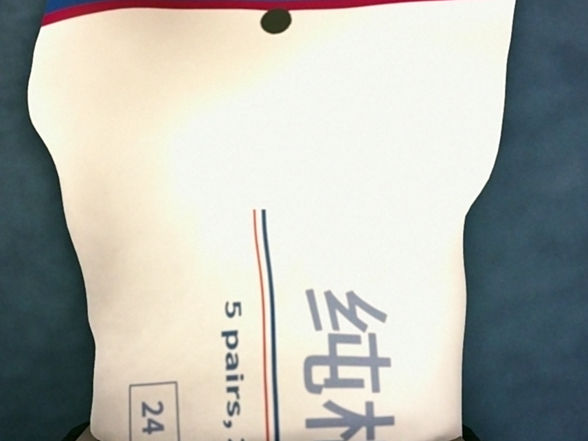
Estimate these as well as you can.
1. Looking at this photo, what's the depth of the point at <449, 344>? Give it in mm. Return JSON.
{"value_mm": 152}
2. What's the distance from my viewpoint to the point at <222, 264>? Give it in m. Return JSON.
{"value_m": 0.151}
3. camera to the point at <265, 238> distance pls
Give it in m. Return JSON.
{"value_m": 0.152}
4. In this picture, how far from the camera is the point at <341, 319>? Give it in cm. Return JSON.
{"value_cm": 15.0}
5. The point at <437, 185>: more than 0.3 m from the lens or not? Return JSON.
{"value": false}
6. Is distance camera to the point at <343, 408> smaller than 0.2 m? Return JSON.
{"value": true}
